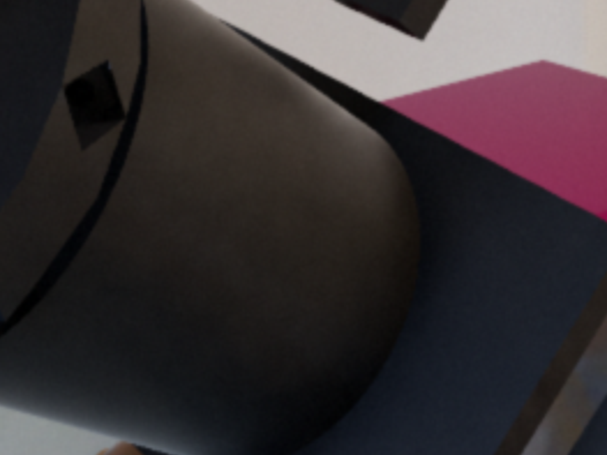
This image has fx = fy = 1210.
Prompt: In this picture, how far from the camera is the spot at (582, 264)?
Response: 152 mm

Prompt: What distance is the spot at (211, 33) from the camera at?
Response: 147 mm

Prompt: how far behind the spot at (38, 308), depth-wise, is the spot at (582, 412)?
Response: 1868 mm

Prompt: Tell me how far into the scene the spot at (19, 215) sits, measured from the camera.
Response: 119 mm

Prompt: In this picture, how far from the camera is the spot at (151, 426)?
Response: 156 mm

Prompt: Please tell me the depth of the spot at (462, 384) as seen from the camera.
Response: 157 mm

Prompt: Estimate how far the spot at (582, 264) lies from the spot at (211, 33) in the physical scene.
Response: 54 mm

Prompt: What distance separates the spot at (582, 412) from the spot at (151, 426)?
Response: 1927 mm

